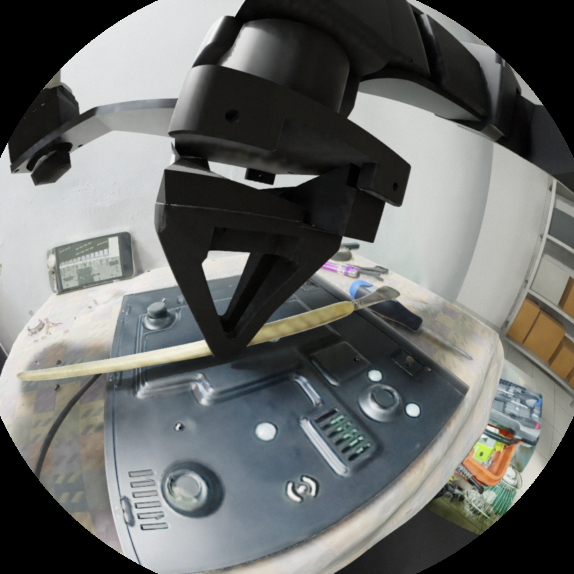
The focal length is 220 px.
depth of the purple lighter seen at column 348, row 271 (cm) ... 31.9
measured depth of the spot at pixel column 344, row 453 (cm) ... 7.0
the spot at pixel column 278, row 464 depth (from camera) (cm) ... 6.7
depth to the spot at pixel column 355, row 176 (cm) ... 5.5
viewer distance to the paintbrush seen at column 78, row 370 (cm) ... 7.0
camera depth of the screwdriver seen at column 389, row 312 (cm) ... 21.6
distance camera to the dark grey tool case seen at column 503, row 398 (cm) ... 29.6
